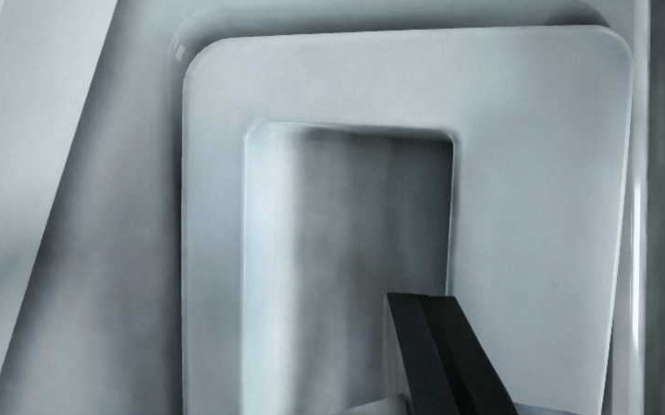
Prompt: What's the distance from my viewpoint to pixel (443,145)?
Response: Estimated at 5.2 inches.

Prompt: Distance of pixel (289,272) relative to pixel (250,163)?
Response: About 1.2 inches, straight-line.

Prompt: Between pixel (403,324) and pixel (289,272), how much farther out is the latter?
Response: Depth difference is 2.0 inches.

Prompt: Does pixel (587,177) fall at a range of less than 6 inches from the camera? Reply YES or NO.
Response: YES

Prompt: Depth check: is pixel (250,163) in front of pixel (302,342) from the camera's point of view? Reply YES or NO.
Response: YES

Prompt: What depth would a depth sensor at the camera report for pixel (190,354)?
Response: Pixel (190,354) sits about 4.4 inches away.

